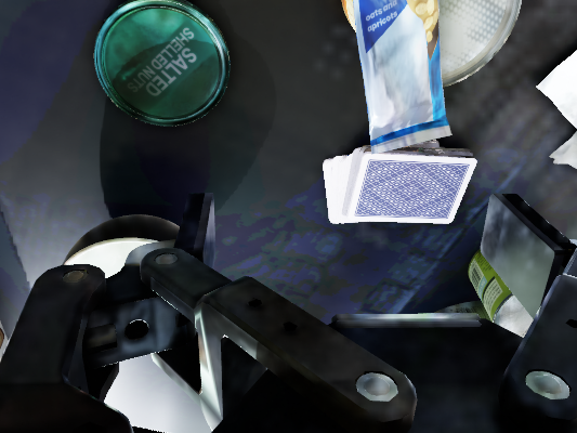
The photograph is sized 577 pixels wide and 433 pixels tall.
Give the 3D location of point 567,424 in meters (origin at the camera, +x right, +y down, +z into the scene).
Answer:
(0.039, 0.029, 0.074)

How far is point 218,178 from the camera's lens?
40.3 cm

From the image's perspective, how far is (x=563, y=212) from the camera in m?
0.465

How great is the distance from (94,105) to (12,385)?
0.306 meters

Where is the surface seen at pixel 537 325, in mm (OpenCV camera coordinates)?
(43, 19, 90)

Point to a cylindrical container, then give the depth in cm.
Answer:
(503, 25), 28.8 cm

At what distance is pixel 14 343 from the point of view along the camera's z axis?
0.089 meters

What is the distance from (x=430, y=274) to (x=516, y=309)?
8.1 centimetres

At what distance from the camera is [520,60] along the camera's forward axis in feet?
1.206

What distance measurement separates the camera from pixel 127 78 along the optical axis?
1.111 feet

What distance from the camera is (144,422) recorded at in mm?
612

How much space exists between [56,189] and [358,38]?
257 mm

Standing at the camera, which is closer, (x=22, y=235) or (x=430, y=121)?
(x=430, y=121)

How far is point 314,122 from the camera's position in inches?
15.01

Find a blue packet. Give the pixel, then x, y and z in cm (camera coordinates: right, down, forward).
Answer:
(406, 42), at (6.1, -9.0, 27.0)

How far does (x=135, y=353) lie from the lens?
0.378 feet

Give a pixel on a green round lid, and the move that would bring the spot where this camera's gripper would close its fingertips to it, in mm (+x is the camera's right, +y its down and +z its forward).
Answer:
[147, 40], offset (-107, -107, 149)

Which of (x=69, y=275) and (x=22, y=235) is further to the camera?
(x=22, y=235)

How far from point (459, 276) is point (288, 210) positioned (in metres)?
0.190

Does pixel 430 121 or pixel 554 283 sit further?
pixel 430 121
